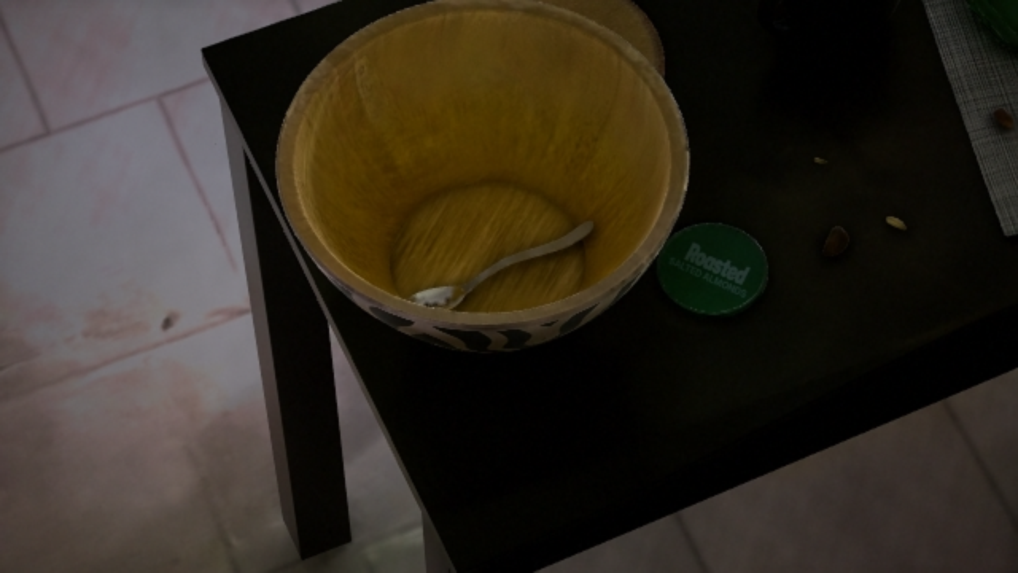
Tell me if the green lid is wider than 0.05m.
Yes

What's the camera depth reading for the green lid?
2.79m

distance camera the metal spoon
2.75m

